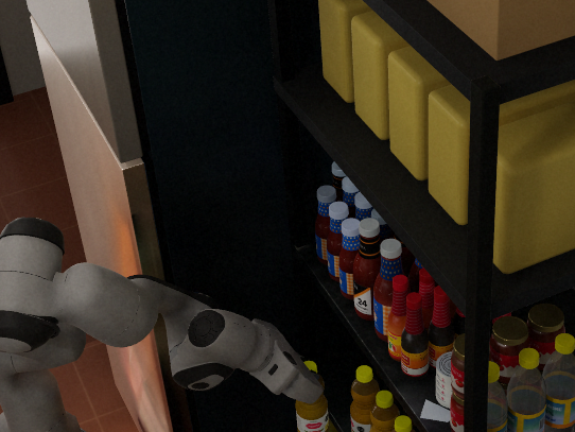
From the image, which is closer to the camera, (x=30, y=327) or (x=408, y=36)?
(x=408, y=36)

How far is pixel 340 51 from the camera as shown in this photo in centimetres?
202.9

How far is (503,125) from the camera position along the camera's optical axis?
169.0 cm

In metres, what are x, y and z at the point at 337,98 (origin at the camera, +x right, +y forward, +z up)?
(0.085, 2.105, 0.200)

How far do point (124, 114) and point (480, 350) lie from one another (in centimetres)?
76.7

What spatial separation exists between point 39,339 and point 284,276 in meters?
0.687

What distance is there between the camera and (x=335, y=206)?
2226 mm

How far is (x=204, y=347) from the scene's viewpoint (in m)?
2.134

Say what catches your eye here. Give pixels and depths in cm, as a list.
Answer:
- vinegar bottle [526, 427]: 190.9 cm

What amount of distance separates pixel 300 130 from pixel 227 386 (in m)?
0.624

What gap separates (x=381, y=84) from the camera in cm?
192.5

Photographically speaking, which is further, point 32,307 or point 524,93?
point 32,307

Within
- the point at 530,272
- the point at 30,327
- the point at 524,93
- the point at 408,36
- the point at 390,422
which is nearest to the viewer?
the point at 524,93

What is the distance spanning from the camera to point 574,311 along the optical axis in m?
2.208

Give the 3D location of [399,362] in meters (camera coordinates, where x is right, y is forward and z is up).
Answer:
(0.193, 2.144, -0.252)

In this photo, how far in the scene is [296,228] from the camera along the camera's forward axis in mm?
2365

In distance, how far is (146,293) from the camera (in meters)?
2.061

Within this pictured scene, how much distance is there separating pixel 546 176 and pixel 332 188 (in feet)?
2.211
